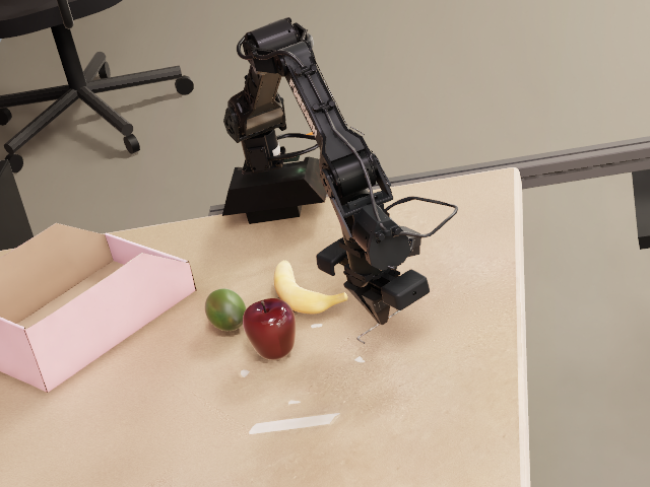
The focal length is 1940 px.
As the crow flies, the point at (246, 305) to the dark red apple at pixel (269, 315) is 0.6 ft.
A straight line from the yellow banana at pixel (315, 299) to the point at (299, 39) would be 1.3 ft long.
The distance between the camera and the green lime at pixel (224, 303) comes out to 9.3 ft.
From where the picture was taken, the dark red apple at pixel (269, 315) is about 9.0 ft away.
